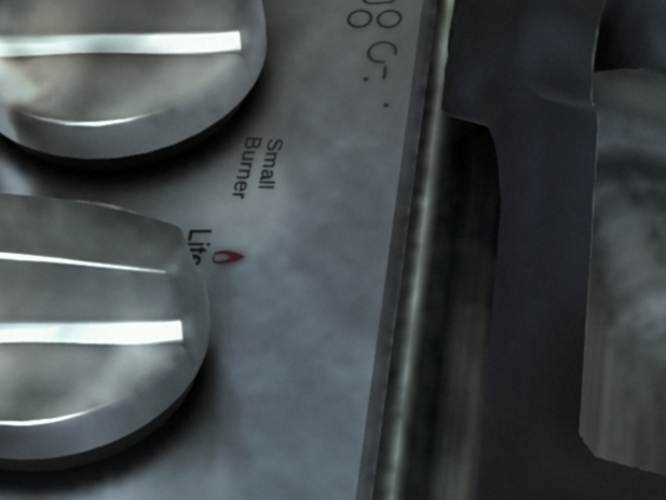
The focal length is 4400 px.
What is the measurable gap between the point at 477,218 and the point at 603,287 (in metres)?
0.043

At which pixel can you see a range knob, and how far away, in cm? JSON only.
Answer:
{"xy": [98, 71], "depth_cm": 77.0}

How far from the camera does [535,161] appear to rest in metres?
0.766

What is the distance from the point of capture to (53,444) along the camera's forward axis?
2.364 ft

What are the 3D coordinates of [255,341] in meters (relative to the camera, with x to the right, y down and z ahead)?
(-0.013, 0.015, 0.743)

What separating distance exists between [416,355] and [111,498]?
78 millimetres

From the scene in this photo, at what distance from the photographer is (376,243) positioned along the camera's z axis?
0.755 meters

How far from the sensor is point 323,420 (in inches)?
28.70

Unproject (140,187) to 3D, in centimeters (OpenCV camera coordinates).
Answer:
(-3.4, -1.1, 77.1)

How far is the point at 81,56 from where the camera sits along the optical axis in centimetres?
77.4

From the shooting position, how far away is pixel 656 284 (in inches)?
33.28

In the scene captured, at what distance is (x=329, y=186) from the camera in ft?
2.512

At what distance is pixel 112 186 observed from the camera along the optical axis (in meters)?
0.772

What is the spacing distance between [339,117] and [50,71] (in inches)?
2.03
